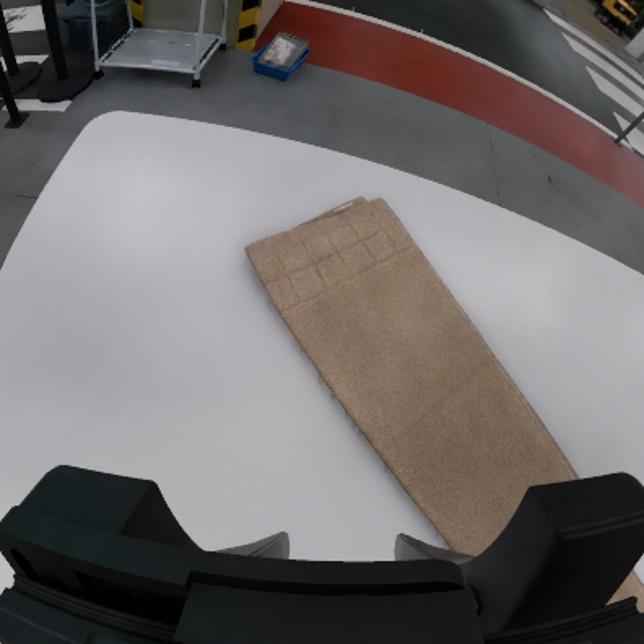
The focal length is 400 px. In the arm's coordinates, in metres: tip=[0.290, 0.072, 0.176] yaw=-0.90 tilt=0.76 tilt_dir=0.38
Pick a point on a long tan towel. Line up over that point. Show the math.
Long tan towel: at (498, 449)
Going straight down, the gripper lands at: (289, 508)
Gap right in the picture ~ 0.194 m
Gap up in the picture ~ 0.048 m
Picture right, in the arm's axes = (cos(yaw), sin(yaw)) = (cos(-0.90), sin(-0.90)) = (0.622, -0.783)
Picture up, in the arm's axes = (-sin(yaw), cos(yaw)) = (0.783, 0.622)
Move = gap right * picture right + gap up * picture up = 0.194 * (0.622, -0.783) + 0.048 * (0.783, 0.622) = (0.158, -0.122) m
Target = tip + move = (0.290, 0.072) + (0.158, -0.122) = (0.448, -0.050) m
Distance to move = sqrt(0.158**2 + (-0.122)**2) = 0.200 m
Lined up to begin with (within 0.02 m)? 0.200 >= 0.02, so no
